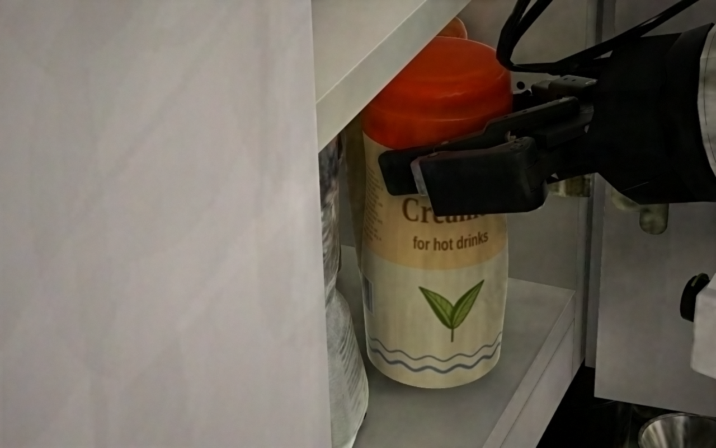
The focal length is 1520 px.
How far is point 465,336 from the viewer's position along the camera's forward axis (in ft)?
2.544

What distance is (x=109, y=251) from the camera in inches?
14.32

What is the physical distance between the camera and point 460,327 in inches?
30.38

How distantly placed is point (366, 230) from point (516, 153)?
149 mm

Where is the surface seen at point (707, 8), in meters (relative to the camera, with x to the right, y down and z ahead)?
(0.183, -0.113, 0.795)

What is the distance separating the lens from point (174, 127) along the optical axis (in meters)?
0.382

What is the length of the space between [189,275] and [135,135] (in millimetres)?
53

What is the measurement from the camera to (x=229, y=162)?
413 millimetres

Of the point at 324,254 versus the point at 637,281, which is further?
the point at 637,281

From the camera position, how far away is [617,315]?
90.2 centimetres

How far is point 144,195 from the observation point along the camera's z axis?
0.374m

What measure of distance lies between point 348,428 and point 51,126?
1.473ft

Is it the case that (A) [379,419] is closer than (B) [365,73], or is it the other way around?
(B) [365,73]

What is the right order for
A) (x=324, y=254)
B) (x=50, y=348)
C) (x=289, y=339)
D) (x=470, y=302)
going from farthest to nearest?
(x=470, y=302) → (x=324, y=254) → (x=289, y=339) → (x=50, y=348)

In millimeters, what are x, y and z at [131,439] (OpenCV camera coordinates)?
(-58, 55, 390)

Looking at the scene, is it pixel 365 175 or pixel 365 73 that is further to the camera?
pixel 365 175

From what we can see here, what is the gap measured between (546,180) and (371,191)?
0.104m

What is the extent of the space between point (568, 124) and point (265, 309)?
0.857ft

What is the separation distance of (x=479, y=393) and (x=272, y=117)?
0.422m

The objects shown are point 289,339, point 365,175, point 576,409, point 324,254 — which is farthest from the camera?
point 576,409

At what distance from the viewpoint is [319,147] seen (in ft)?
1.711

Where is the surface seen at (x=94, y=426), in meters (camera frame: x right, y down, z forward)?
(-0.064, 0.049, 0.372)

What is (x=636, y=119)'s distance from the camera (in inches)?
25.33
